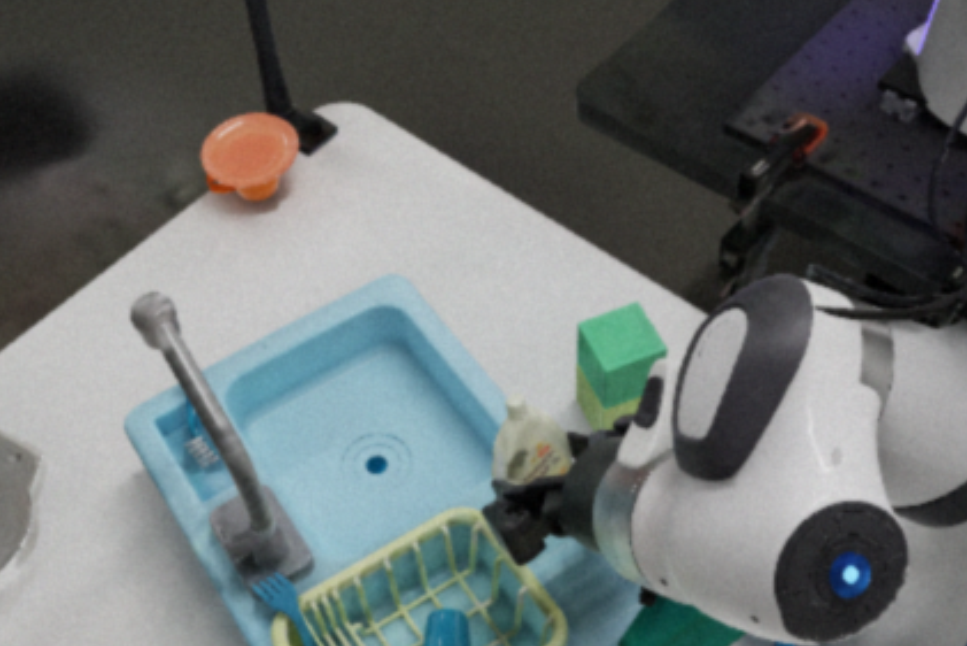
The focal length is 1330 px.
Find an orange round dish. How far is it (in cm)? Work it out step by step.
Location: (272, 152)
Endpoints: (202, 150), (298, 150)
Size in pixels = 298 - 202 = 96 px
Physical size ≈ 9.7 cm
Depth = focal length × physical size / size in pixels = 1330 × 9.7 / 96 = 134.4 cm
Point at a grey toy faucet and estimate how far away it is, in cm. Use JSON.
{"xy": [246, 539], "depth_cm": 94.0}
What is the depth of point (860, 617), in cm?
61.6
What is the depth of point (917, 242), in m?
1.077
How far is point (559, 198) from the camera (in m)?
2.294
